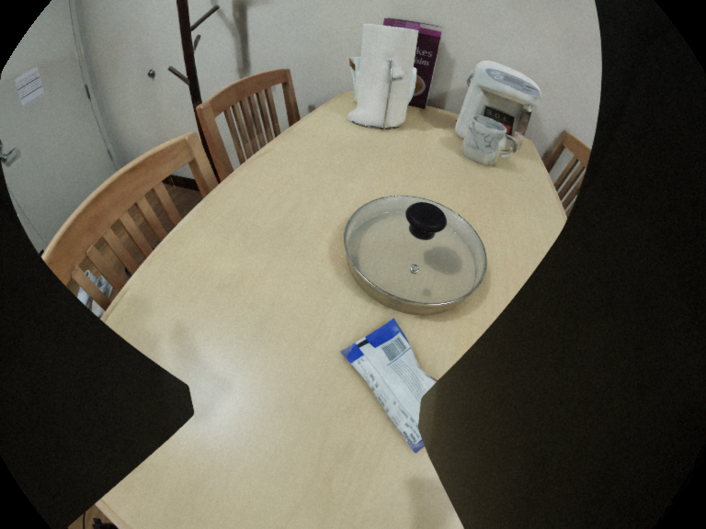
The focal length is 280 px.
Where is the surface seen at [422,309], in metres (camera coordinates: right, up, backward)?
(0.084, -0.055, -0.325)

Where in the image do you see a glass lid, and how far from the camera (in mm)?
(404, 253), 334 mm

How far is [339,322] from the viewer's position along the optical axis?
0.32 meters

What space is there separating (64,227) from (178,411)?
0.45m

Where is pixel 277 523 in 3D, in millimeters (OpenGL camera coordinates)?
(-72, -247, -175)

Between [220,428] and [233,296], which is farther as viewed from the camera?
[233,296]

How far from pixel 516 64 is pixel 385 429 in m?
1.07

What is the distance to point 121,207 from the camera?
0.36 meters

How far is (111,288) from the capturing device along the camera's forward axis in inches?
45.23

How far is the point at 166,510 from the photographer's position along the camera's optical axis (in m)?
0.16

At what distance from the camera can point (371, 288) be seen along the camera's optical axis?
0.34m

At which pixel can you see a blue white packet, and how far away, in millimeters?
[404, 387], 255 millimeters

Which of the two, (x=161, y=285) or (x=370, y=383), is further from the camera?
(x=161, y=285)

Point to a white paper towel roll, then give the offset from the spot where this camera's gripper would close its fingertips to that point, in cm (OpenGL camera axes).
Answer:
(377, 66), offset (7.7, 53.3, -48.4)

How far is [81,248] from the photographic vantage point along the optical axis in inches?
11.43

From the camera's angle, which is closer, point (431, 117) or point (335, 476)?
point (335, 476)

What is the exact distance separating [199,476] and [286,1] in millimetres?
1330

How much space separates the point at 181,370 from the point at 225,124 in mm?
1387

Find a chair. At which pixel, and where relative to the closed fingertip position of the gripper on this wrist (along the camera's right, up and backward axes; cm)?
(209, 114), offset (-36.0, 43.9, -50.8)

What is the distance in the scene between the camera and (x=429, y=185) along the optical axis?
1.712ft

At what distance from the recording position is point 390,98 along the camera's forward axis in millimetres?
621
